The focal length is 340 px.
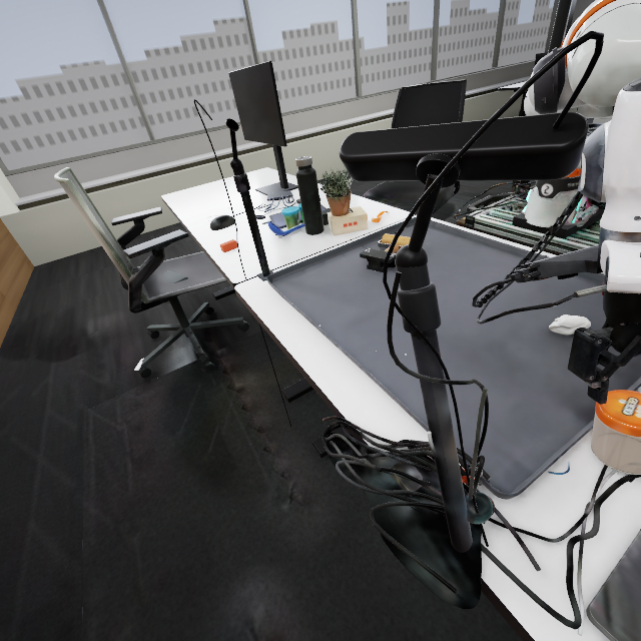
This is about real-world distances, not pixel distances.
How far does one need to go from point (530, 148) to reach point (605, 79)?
441mm

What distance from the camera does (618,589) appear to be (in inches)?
14.01

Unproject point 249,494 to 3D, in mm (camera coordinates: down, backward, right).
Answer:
(658, -1288, -267)

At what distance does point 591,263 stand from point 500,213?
0.93m

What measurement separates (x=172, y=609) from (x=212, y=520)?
25.8 cm

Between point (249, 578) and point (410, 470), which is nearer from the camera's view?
point (410, 470)

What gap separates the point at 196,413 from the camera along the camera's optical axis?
1.65m

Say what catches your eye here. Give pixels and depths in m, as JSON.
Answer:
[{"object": "jar", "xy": [616, 451], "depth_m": 0.440}, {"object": "light wooden box", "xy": [355, 223], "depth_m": 1.254}, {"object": "black monitor", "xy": [267, 127], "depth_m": 1.659}, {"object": "black flask", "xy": [304, 188], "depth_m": 1.198}]

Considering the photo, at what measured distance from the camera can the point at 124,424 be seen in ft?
5.45

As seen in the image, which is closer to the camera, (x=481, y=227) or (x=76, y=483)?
(x=481, y=227)

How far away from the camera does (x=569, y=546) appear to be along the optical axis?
1.298ft

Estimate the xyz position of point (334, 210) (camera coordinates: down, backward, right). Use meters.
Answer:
(-0.403, -1.248, 0.050)

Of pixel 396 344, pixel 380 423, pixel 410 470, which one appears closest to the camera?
pixel 410 470

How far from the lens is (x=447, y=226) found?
3.686 ft

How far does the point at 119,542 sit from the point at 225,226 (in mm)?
1278

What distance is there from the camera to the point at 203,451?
1472 millimetres

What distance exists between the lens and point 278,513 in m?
1.22

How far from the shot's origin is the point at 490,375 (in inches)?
24.40
